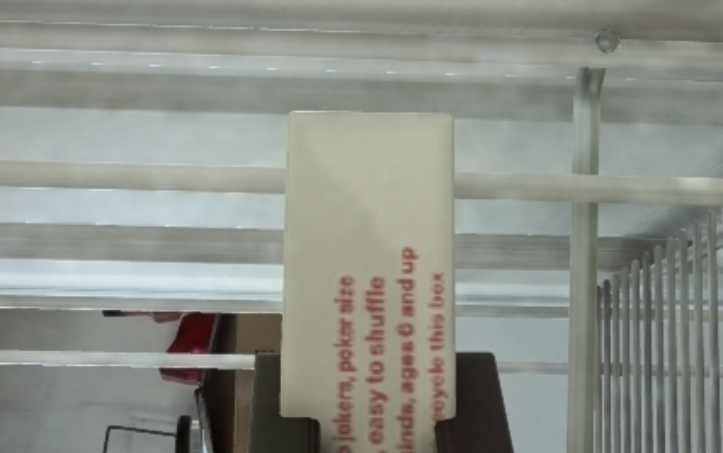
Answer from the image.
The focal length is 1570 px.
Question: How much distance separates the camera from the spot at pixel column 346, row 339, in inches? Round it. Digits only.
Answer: 6

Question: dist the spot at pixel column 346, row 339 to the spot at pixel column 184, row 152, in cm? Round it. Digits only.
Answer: 23

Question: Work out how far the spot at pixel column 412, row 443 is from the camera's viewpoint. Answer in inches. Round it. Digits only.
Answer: 6

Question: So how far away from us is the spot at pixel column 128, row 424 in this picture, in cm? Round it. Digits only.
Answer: 179

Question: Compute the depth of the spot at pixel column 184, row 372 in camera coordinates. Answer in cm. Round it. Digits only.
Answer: 169

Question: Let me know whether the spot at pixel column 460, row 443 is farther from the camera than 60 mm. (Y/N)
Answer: Y

